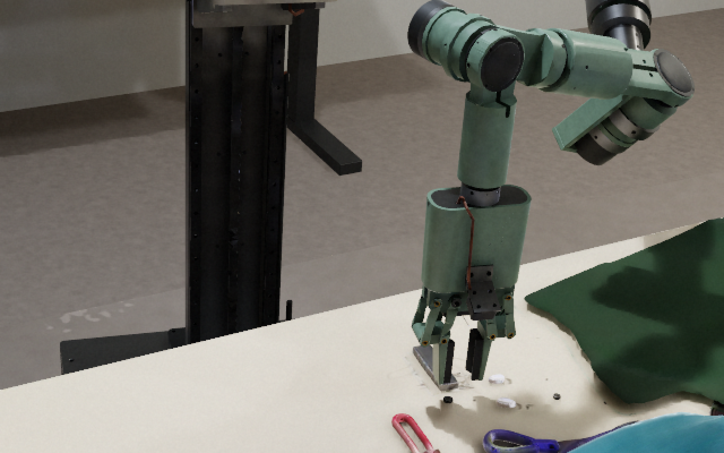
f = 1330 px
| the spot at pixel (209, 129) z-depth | 6.5 feet |
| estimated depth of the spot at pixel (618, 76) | 4.3 feet |
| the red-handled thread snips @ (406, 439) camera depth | 4.2 feet |
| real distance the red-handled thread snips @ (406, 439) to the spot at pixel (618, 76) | 1.4 feet |
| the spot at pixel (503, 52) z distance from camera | 3.8 feet |
